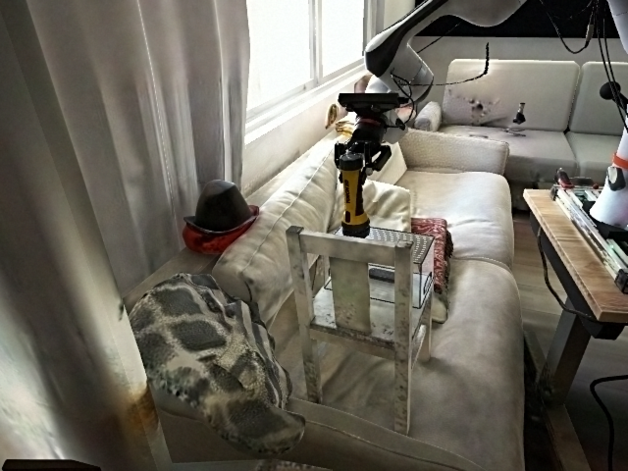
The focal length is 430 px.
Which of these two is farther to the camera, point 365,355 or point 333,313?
point 365,355

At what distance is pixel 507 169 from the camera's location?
8.647 feet

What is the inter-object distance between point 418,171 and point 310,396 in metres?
1.784

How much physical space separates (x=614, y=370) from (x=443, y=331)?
0.870 metres

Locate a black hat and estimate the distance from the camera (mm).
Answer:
(217, 199), 1161 mm

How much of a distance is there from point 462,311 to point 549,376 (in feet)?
1.157

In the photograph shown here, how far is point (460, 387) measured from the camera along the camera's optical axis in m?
1.121

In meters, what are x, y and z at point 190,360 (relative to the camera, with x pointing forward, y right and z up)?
(0.800, -0.227, -0.230)

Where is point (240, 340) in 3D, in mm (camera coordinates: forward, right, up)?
(873, -147, -210)

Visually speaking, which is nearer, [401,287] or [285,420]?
[285,420]

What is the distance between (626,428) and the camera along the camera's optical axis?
1457 millimetres

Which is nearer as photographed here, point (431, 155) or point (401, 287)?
point (401, 287)

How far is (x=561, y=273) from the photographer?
3.824 ft

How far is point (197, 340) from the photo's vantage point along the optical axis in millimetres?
843

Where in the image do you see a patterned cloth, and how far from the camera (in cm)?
(253, 364), 82.5 cm

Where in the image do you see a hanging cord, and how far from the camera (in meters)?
(610, 447), 1.009 meters

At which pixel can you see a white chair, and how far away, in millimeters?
(371, 327), 982 millimeters

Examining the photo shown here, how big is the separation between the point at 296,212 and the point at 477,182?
1.296 metres

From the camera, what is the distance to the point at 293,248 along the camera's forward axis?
36.13 inches

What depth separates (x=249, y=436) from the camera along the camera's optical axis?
737 millimetres

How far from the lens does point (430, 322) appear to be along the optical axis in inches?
47.08
